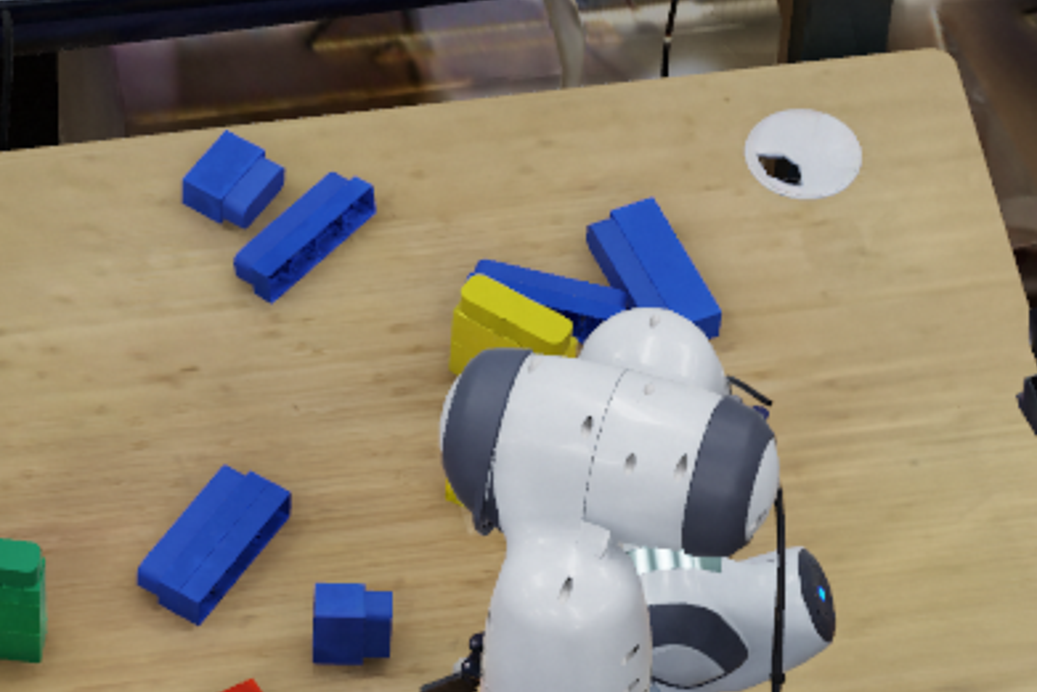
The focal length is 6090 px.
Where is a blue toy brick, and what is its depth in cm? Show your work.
Pixel: (351, 621)
Endpoints: (312, 624), (391, 624)
Size in the image = 391 − 312 = 79 px
Physical size ≈ 5.9 cm
Depth = focal length × physical size / size in the image = 6090 × 5.9 / 79 = 454.8 cm
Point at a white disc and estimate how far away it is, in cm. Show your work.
Pixel: (823, 147)
Endpoints: (747, 152), (858, 152)
Size in the image = 858 − 747 = 111 px
Physical size ≈ 8.9 cm
Depth = focal length × physical size / size in the image = 6090 × 8.9 / 111 = 488.3 cm
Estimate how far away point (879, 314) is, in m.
4.806
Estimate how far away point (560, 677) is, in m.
3.884
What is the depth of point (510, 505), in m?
3.888
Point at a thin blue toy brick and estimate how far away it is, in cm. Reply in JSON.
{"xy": [340, 210], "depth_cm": 481.7}
